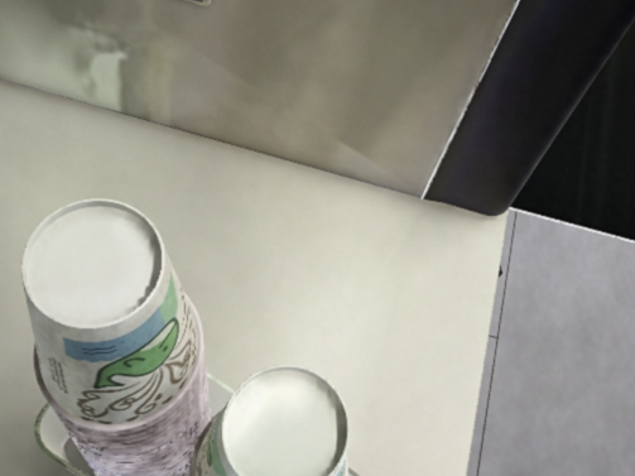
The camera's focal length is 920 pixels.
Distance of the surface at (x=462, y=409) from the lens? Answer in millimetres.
762
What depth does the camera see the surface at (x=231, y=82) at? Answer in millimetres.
749
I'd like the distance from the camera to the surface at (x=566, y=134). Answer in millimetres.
1933
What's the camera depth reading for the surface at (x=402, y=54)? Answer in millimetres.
665
